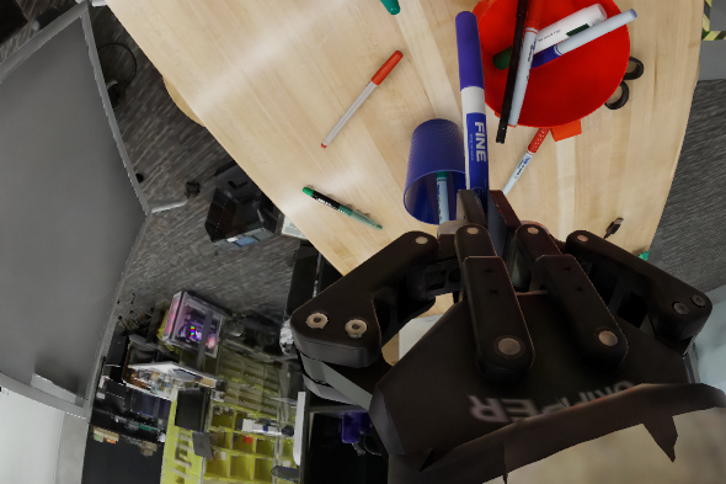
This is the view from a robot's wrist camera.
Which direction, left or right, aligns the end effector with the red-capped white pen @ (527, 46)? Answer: right
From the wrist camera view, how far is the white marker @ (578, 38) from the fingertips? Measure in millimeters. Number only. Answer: 193
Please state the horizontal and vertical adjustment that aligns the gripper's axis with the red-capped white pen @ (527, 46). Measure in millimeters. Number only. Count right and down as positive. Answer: 66, -79
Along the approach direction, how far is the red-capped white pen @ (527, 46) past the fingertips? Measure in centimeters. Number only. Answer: 15.0
